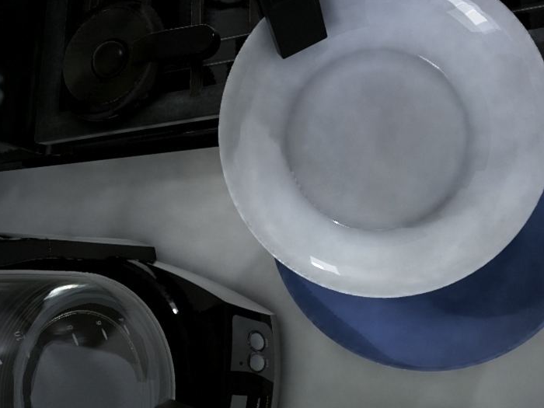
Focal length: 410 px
The distance between the lens and the white dish at (401, 116) is 19.1 cm.
The estimated depth of the surface at (475, 90) from the camera is 17.6 cm.
Of the surface at (158, 309) and the surface at (324, 112), the lower depth value goes to the surface at (324, 112).
Of the surface at (432, 35) and the surface at (270, 376), the one sitting further away is the surface at (270, 376).
